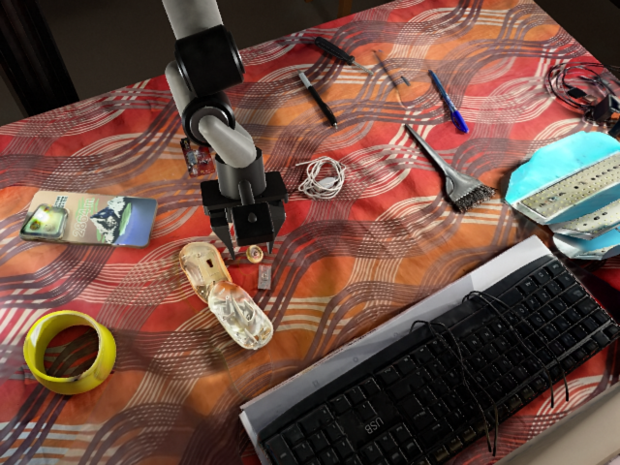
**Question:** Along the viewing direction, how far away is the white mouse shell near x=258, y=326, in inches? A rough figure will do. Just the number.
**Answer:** 28

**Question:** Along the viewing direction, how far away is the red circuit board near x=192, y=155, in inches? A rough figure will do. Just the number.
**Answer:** 33

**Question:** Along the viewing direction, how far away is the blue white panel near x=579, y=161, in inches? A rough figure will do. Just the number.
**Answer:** 35

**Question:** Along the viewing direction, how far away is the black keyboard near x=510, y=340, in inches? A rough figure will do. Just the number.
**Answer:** 27

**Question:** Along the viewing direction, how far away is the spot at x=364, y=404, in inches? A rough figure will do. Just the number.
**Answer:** 25

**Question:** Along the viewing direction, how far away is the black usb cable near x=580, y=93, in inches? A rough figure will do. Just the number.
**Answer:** 38

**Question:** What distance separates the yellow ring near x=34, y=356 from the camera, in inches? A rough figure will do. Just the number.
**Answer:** 26

